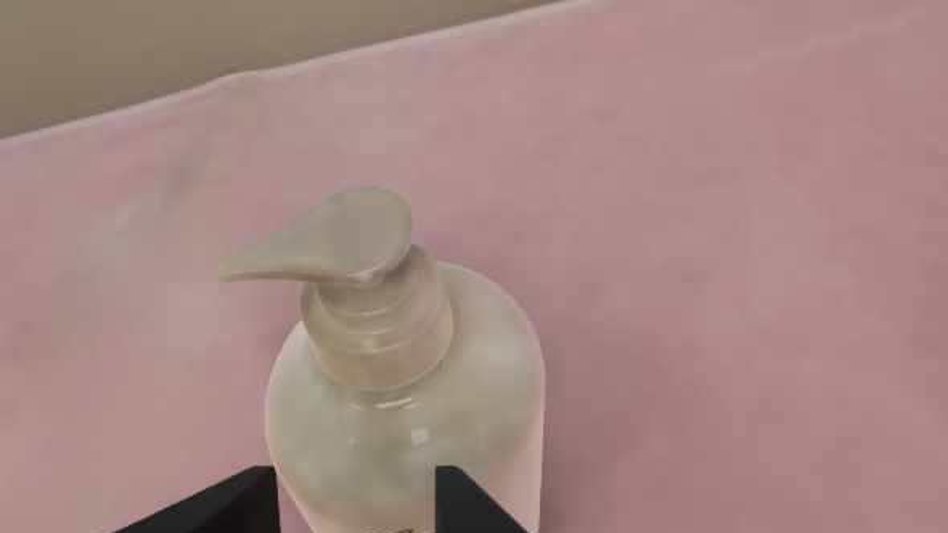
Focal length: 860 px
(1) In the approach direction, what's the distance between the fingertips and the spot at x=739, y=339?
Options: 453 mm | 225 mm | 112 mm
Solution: 225 mm
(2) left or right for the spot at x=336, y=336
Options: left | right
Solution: left
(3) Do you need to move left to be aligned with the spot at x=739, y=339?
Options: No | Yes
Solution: No
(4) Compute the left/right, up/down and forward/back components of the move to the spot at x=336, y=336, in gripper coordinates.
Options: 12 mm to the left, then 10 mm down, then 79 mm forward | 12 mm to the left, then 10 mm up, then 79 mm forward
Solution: 12 mm to the left, then 10 mm down, then 79 mm forward
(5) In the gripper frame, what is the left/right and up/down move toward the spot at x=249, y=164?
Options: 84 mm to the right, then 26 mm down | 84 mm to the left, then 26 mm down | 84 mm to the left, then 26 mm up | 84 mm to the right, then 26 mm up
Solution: 84 mm to the left, then 26 mm down
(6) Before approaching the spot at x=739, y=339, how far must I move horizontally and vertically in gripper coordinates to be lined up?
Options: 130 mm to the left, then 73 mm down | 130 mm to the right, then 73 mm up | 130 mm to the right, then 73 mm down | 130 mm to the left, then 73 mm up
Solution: 130 mm to the right, then 73 mm down
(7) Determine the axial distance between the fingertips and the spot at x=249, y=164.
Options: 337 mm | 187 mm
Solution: 337 mm
